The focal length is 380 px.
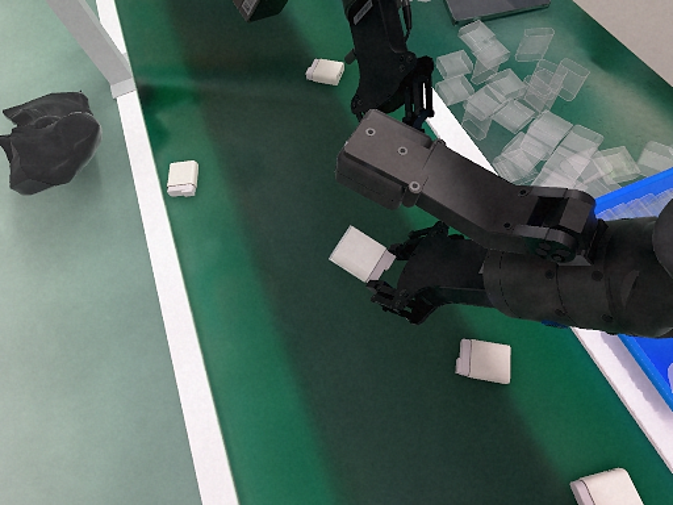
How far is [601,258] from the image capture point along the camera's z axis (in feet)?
0.571

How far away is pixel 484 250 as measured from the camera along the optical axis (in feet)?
0.857

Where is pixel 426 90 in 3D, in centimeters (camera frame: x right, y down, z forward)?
(8.0, -14.3, 33.6)

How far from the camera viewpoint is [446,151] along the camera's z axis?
20.0 cm

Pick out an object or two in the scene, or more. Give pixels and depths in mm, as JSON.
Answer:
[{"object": "white component", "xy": [388, 257], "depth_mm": 379}, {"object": "loose clear case", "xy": [450, 95], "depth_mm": 563}, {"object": "rounded rectangular block", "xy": [348, 251], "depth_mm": 374}]

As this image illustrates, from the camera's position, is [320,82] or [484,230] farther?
[320,82]

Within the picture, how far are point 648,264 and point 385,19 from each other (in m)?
0.300

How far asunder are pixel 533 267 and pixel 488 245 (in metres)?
0.028

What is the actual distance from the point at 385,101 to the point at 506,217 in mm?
207

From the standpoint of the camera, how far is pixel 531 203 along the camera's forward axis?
0.611ft

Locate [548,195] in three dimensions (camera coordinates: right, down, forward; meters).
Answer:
(0.102, -0.027, 0.183)

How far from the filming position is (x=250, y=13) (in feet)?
1.004

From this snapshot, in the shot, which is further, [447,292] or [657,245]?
[447,292]

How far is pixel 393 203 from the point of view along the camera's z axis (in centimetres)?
20.9

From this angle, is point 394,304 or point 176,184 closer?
point 394,304

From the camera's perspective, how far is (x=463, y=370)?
0.408 meters

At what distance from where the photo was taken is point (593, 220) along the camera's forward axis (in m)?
0.175

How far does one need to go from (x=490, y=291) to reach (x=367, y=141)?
117 mm
